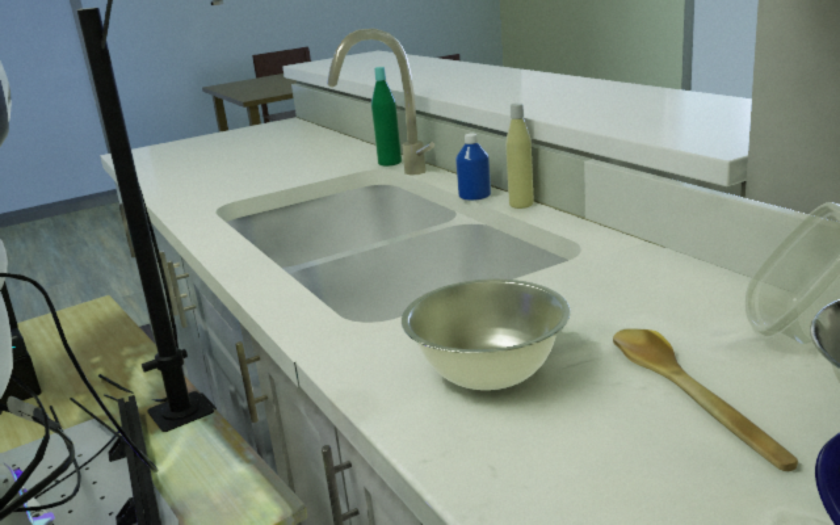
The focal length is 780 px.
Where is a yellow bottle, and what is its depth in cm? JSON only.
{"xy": [523, 198], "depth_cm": 150.4}
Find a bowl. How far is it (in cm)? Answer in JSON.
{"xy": [449, 323], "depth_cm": 100.7}
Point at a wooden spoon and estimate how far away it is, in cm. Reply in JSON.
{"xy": [655, 355], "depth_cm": 93.7}
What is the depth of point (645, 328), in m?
1.019
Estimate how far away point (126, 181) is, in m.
1.053
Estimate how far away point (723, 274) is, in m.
1.149
